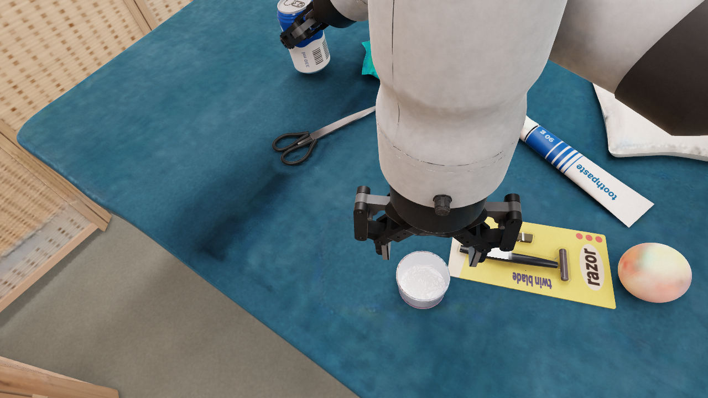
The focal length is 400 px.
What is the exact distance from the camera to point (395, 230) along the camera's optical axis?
0.351m

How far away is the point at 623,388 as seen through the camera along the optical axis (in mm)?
403

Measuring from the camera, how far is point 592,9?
181mm

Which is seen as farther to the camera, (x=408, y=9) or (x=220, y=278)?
(x=220, y=278)

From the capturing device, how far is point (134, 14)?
1.199 m

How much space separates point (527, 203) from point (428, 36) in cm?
42.9

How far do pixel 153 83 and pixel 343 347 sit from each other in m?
0.613

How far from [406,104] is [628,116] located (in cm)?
50.0

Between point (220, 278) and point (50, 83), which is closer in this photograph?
point (220, 278)

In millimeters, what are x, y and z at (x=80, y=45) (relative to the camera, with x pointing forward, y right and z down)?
(1141, -785, -442)

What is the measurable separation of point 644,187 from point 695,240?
85 millimetres

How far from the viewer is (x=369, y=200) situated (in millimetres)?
338

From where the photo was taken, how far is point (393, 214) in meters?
0.333

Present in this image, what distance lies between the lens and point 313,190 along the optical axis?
0.578 metres

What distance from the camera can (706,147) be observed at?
517mm

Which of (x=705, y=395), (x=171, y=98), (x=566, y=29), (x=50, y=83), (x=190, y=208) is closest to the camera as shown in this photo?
(x=566, y=29)

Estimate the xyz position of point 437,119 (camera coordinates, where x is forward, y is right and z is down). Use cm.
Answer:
(19.4, 4.1, -3.9)
